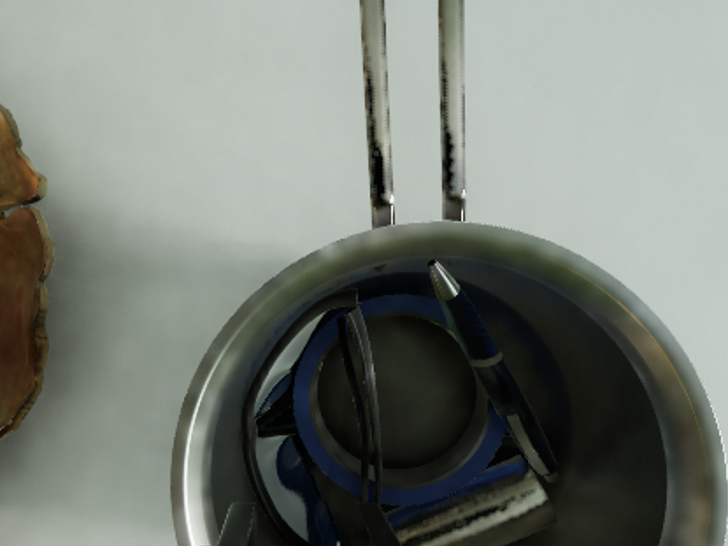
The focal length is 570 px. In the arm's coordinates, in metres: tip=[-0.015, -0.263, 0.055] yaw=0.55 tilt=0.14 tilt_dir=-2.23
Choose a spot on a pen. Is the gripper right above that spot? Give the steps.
Pen: pixel (504, 401)
Going straight down, the gripper lands at: (330, 427)
Gap right in the picture ~ 0.072 m
Gap up in the picture ~ 0.023 m
Picture right, in the arm's axes = (cos(yaw), sin(yaw)) = (cos(0.55), sin(0.55)) = (0.853, 0.523)
Picture up, in the arm's axes = (-sin(yaw), cos(yaw)) = (-0.523, 0.853)
Move = gap right * picture right + gap up * picture up = 0.072 * (0.853, 0.523) + 0.023 * (-0.523, 0.853) = (0.049, 0.057) m
Goal = tip + move = (-0.015, -0.263) + (0.049, 0.057) = (0.034, -0.206) m
Length of the move = sqrt(0.049**2 + 0.057**2) = 0.075 m
Lined up (within 0.02 m)? 0.075 >= 0.02, so no
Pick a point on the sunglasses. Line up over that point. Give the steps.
Sunglasses: pixel (290, 502)
Going straight down, the gripper lands at: (330, 427)
Gap right in the picture ~ -0.018 m
Gap up in the picture ~ -0.032 m
Picture right, in the arm's axes = (cos(yaw), sin(yaw)) = (cos(0.55), sin(0.55)) = (0.853, 0.523)
Picture up, in the arm's axes = (-sin(yaw), cos(yaw)) = (-0.523, 0.853)
Move = gap right * picture right + gap up * picture up = -0.018 * (0.853, 0.523) + (-0.032) * (-0.523, 0.853) = (0.001, -0.037) m
Goal = tip + move = (-0.015, -0.263) + (0.001, -0.037) = (-0.014, -0.300) m
Length of the move = sqrt(0.001**2 + (-0.037)**2) = 0.037 m
Lined up to begin with (within 0.02 m)? 0.037 >= 0.02, so no
